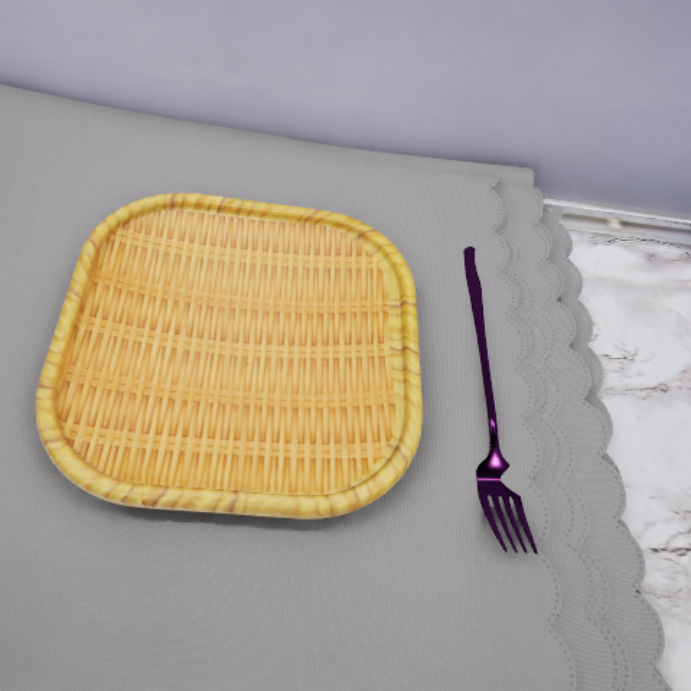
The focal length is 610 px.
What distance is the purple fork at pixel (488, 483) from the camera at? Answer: 33.9 centimetres
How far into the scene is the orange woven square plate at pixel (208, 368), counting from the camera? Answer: 34.3 centimetres
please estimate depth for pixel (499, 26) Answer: 37.9 centimetres
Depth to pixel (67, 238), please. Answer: 38.1 centimetres
